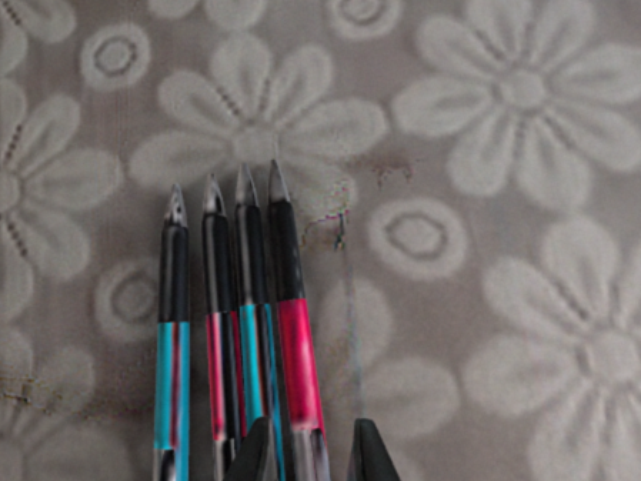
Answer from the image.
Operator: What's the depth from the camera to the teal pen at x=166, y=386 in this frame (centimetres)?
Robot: 14.4 centimetres
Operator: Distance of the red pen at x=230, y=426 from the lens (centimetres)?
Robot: 14.1 centimetres
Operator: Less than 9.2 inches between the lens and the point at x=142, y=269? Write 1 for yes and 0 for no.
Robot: 1
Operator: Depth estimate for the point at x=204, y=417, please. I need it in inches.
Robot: 6.0 inches
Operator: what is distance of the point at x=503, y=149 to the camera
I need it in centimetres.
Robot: 16.4 centimetres
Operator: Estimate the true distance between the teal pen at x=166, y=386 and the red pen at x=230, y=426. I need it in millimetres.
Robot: 24 millimetres
